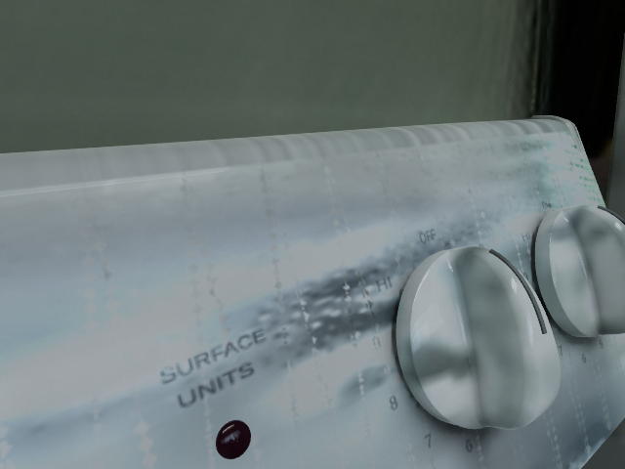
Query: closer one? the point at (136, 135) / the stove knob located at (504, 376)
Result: stove knob located at (504, 376)
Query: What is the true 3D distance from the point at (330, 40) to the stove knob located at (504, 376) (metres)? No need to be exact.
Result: 0.25
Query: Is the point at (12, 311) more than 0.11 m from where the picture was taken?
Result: No.
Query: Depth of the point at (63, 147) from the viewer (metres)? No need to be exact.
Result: 0.19
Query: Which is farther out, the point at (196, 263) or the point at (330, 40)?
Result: point at (330, 40)
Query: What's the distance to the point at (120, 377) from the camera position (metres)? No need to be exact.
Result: 0.07
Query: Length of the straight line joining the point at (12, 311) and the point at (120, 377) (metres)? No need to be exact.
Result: 0.02
